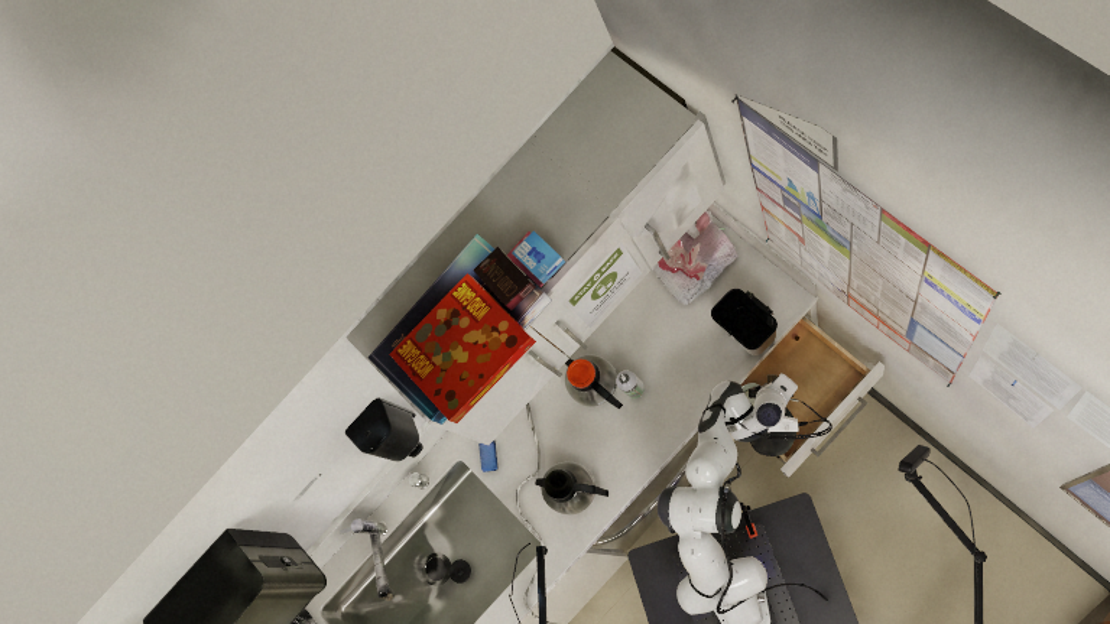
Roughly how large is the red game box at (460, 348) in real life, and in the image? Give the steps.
Physical size ≈ 27.1 cm
Edges: (420, 389), (502, 307)
Size in the image = √((502 - 420)² + (389 - 307)²) = 116 px
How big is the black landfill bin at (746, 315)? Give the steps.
Physical size ≈ 21.6 cm
Edges: (721, 297), (772, 342)
Size in the image = √((772 - 721)² + (342 - 297)²) = 68 px
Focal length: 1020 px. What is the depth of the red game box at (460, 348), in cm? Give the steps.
Depth = focal length · physical size / size in the image = 1020 · 27.1 / 116 = 238.3 cm
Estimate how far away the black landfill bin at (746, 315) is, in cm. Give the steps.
Depth = focal length · physical size / size in the image = 1020 · 21.6 / 68 = 324.0 cm
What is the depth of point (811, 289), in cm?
318.5
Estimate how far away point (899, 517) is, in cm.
381.8
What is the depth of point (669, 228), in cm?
279.9
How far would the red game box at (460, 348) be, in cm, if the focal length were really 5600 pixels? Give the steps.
Depth = focal length · physical size / size in the image = 5600 · 27.1 / 116 = 1308.3 cm
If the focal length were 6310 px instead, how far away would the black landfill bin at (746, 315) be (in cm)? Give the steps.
Depth = focal length · physical size / size in the image = 6310 · 21.6 / 68 = 2004.4 cm
